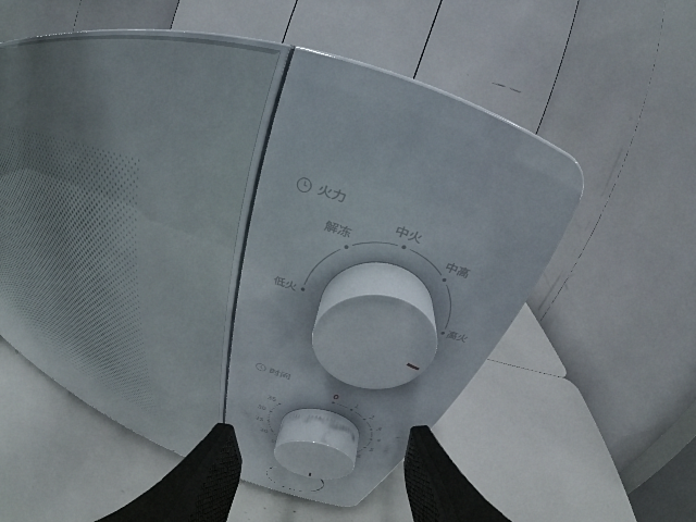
<question>Horizontal alignment with the spot at (x=162, y=181) requires moving which way, left or right?</question>
<answer>Left</answer>
<question>Which one is less far from the gripper tips: the spot at (x=114, y=488) or the spot at (x=30, y=372)?</question>
<answer>The spot at (x=114, y=488)</answer>
<question>How far away along the pointing direction is the spot at (x=162, y=181) from the gripper fingertips, in centimeters?</question>
<answer>2 cm</answer>
<question>in the cam frame, jaws up or down toward the spot at (x=162, y=181)</question>
<answer>Up</answer>
